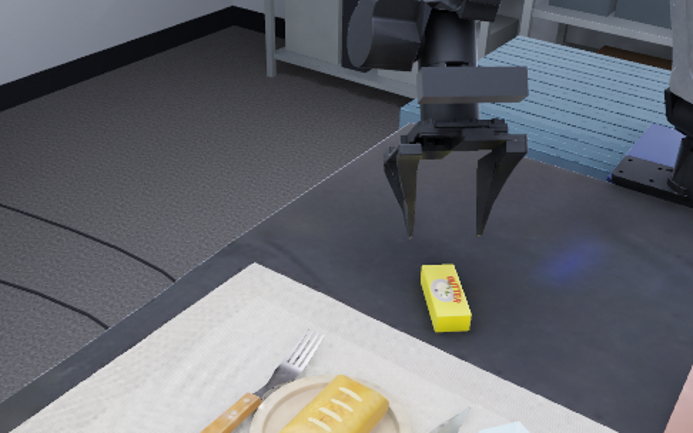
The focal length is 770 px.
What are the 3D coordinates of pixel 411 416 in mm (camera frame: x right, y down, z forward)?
(55, 170, 646)

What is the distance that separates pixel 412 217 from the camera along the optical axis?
0.747 metres

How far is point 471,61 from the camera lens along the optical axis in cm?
72.0

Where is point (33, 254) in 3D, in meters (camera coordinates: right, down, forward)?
(-0.910, 0.111, 2.256)

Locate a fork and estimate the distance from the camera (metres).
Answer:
[227,419], 0.623 metres

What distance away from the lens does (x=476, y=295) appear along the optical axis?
795 millimetres

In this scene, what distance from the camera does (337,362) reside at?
27.62 inches

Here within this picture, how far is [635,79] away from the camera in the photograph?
1.345 m

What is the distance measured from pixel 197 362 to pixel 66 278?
1.599 meters

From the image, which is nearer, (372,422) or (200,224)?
(372,422)

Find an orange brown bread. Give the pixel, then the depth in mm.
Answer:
[344, 429], 586 mm

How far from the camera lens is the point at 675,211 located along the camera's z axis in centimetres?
94.9

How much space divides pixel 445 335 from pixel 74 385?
1.121ft

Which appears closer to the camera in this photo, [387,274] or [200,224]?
[387,274]

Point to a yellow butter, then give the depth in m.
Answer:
[442,299], 0.752 m

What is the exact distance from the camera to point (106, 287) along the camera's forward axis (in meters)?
2.131

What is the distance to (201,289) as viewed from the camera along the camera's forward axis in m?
0.793

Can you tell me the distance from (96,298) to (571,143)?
4.699 feet

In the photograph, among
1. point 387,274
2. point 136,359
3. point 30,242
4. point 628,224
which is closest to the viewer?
point 136,359

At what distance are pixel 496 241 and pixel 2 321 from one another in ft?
5.119
